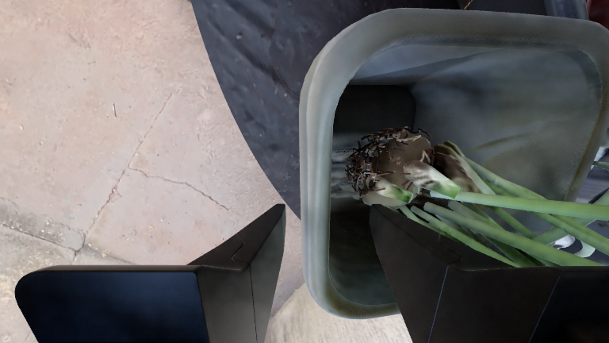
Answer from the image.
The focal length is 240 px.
wrist cam up-down from the tool axis to the point at (566,13) (cm; count up as positive) = 9
vertical aim offset for the point at (560,1), gripper frame (cm; count up as positive) = 10
TCP move to the point at (568,165) (L/R, U/D, F/B) (cm; positive means right and up and forward) = (14, 1, 3)
depth at the point at (560,1) (cm) = 13
fingertip-to-point at (566,13) lateral offset (cm; use signs: + is right) = 14
tool tip to the point at (566,13) along axis (cm) = 6
